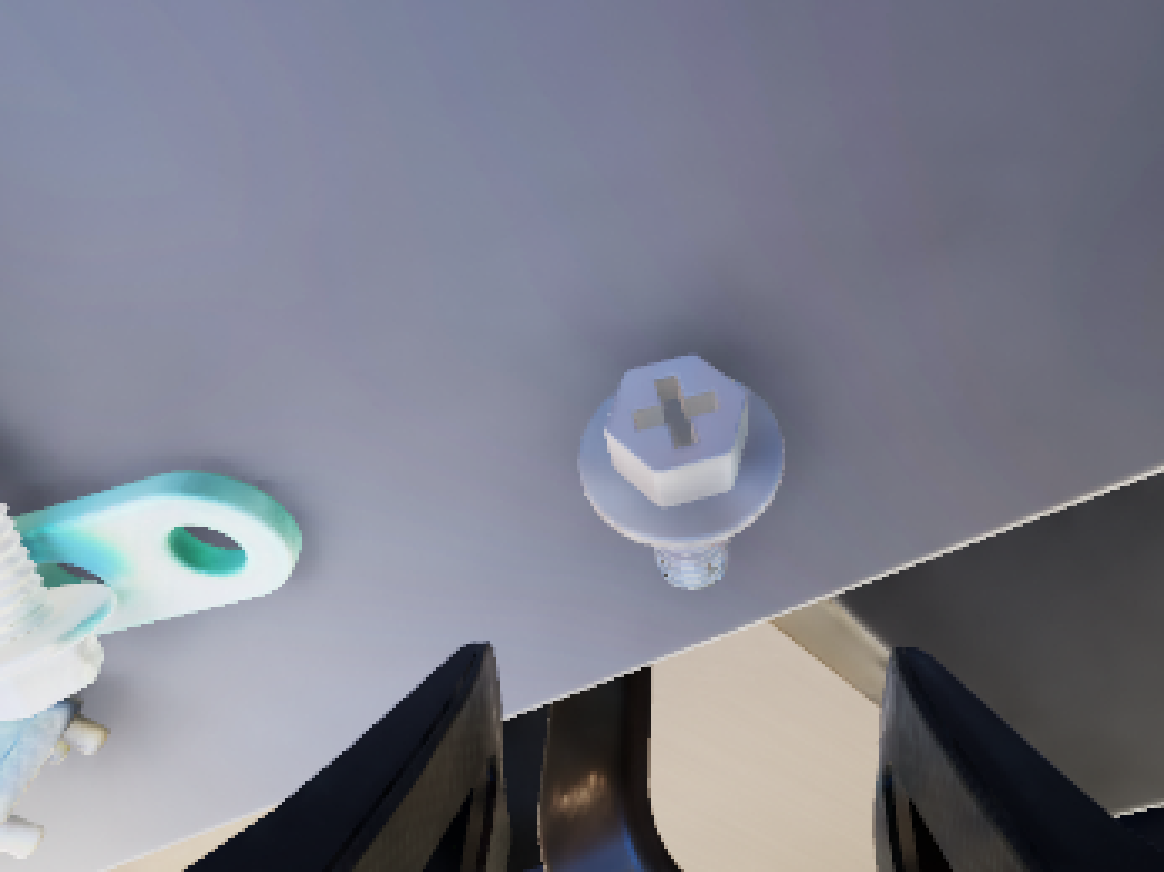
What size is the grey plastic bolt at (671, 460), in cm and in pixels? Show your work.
Actual size ≈ 3.2 cm
Opposite edges: (597, 412), (757, 516)
Size in pixels = √((757 - 597)² + (516 - 412)²) = 191 px
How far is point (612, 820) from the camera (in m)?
0.28
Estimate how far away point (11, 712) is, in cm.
16.1
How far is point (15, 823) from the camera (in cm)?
19.7
